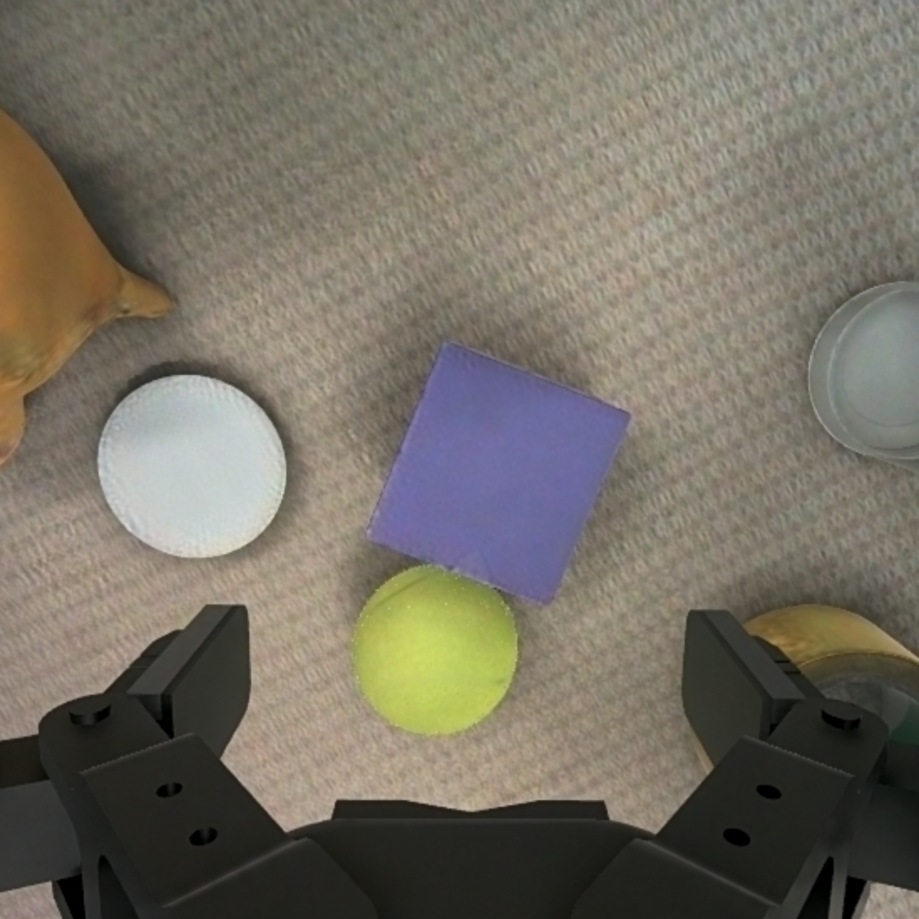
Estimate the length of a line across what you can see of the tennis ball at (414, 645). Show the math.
True size: about 6.3 cm
Endpoints: (358, 624), (510, 681)
Size in pixels = sqrt((510 - 358)^2 + (681 - 624)^2) = 162 px
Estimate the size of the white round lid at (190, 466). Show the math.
True size: about 7.7 cm
Endpoints: (97, 466), (286, 466)
Size in pixels = 286 - 97 = 189 px
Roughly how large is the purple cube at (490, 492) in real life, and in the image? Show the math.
True size: about 7.4 cm
Endpoints: (458, 573), (538, 373)
Size in pixels = sqrt((538 - 458)^2 + (573 - 373)^2) = 215 px
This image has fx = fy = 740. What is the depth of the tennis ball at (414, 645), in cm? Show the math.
Depth = focal length * true size / size in pixels = 740 * 6.3 / 162 = 28.8 cm
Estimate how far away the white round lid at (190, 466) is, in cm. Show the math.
Depth = focal length * true size / size in pixels = 740 * 7.7 / 189 = 30.1 cm
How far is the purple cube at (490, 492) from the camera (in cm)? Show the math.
Depth = focal length * true size / size in pixels = 740 * 7.4 / 215 = 25.5 cm
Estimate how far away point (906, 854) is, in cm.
9.6
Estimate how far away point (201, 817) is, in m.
0.071
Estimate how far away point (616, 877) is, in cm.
6.1
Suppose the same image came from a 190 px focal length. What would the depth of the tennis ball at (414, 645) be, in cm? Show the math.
Depth = focal length * true size / size in pixels = 190 * 6.3 / 162 = 7.4 cm
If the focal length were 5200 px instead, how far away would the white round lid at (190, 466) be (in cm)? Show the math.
Depth = focal length * true size / size in pixels = 5200 * 7.7 / 189 = 211.9 cm
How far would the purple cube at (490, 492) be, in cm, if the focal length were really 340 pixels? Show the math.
Depth = focal length * true size / size in pixels = 340 * 7.4 / 215 = 11.7 cm
